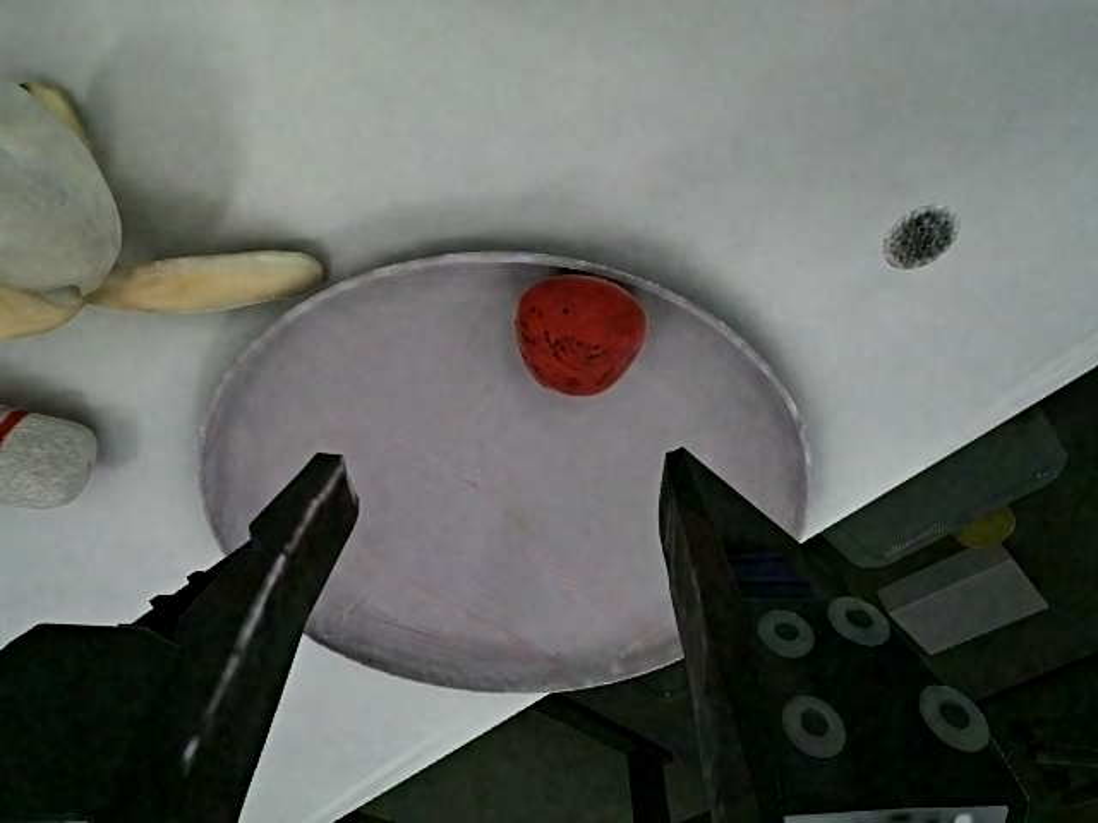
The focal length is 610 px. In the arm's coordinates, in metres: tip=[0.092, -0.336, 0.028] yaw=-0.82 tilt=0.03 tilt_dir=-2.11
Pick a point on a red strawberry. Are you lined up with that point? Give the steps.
Red strawberry: at (584, 354)
Going straight down, the gripper lands at: (524, 259)
Error right in the picture ≈ 0.020 m
Error up in the picture ≈ -0.018 m
Picture right, in the arm's axes = (cos(yaw), sin(yaw)) = (cos(-0.82), sin(-0.82)) = (0.682, -0.731)
Picture up, in the arm's axes = (-sin(yaw), cos(yaw)) = (0.731, 0.682)
Move = error right * picture right + error up * picture up = 0.020 * (0.682, -0.731) + (-0.018) * (0.731, 0.682) = (0.000, -0.027) m
New position = tip + move = (0.092, -0.336) + (0.000, -0.027) = (0.092, -0.363) m
Length of the move = sqrt(0.000^2 + (-0.027)^2) = 0.027 m
Lined up (within 0.02 m)? 0.027 >= 0.02, so no
